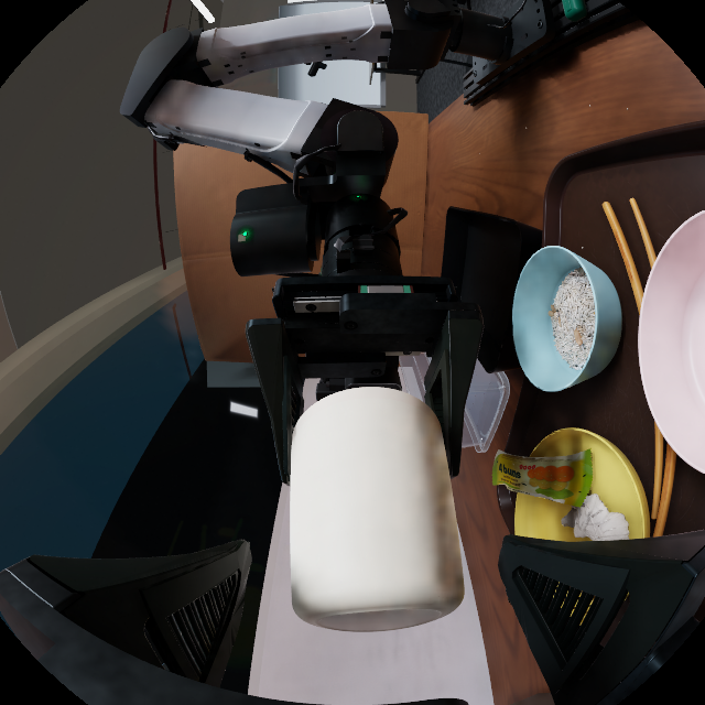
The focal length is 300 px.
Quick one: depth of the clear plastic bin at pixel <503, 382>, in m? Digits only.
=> 0.362
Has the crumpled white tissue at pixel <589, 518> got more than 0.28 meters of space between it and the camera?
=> No
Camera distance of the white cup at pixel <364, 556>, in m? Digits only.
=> 0.070
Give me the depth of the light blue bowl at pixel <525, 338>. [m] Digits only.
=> 0.264
